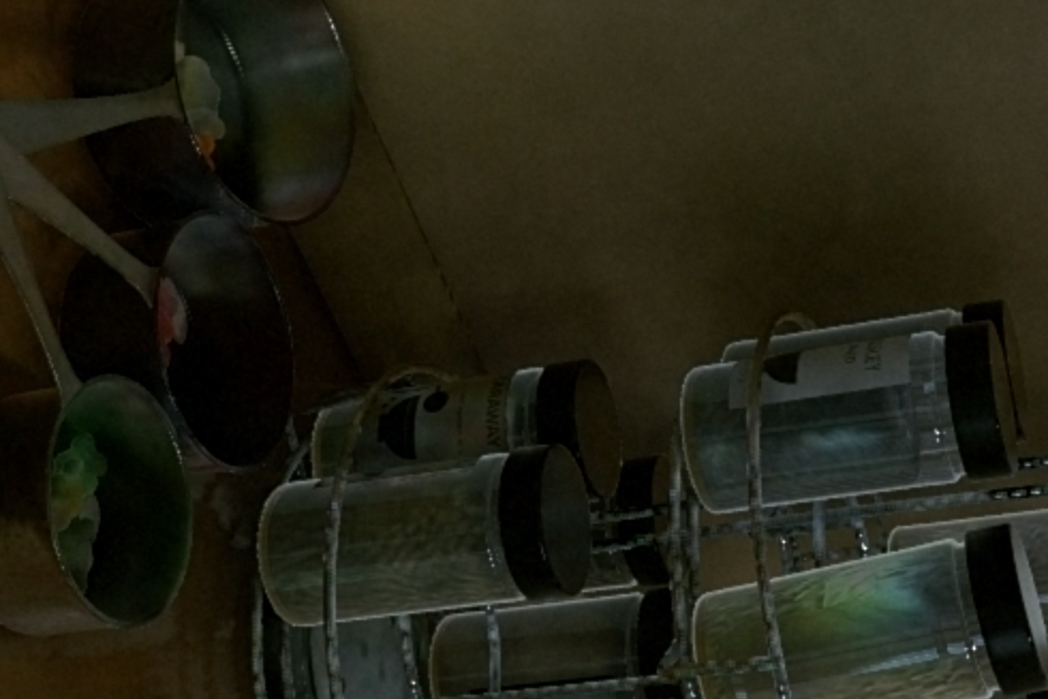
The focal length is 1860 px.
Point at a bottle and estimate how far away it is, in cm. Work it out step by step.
Location: (813, 435)
Edge pixels: (844, 344), (863, 493)
Span in pixels = sqrt((863 - 844)^2 + (493 - 344)^2) = 150 px
True span: about 4.2 cm
Depth = focal length * true span / span in pixels = 1860 * 4.2 / 150 = 52.1 cm
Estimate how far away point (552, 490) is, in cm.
53.4
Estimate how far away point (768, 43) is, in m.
0.576
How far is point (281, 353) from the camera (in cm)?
54.9
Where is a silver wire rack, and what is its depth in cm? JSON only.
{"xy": [388, 678], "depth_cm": 62.4}
